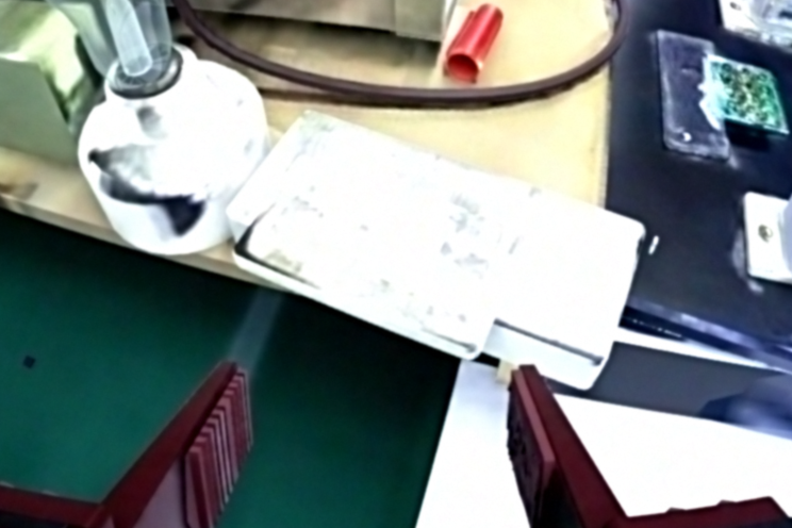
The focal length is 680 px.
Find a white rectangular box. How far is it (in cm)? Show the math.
Position in the image: (529, 254)
Edges: (245, 185), (621, 314)
Size in the image = √((621 - 245)² + (314 - 185)²) = 398 px
Physical size ≈ 15.1 cm
Depth = focal length · physical size / size in the image = 680 · 15.1 / 398 = 25.8 cm
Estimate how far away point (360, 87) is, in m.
0.321
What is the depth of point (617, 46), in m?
0.350
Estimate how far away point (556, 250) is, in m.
0.242
